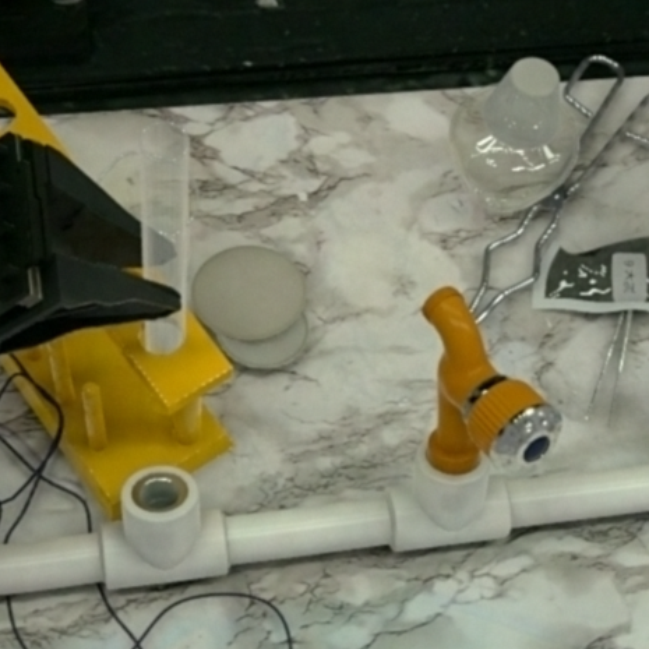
Out of the orange faucet located at (526, 437) and the small dark packet located at (574, 277), which is closer in? Tell me briefly. The nearer one is the orange faucet.
How much distance separates the camera from the clear test tube located at (169, 140), in millimetres? Tell me briefly. It's 563mm away.
Please tell me the depth of the grey round disc located at (249, 286) as seen from the camera. I need it in millimetres. Tell me briefly. Approximately 802mm.
Say which is nearer to the lens: point (137, 229) or point (311, 431). Tell me briefly. That's point (137, 229).
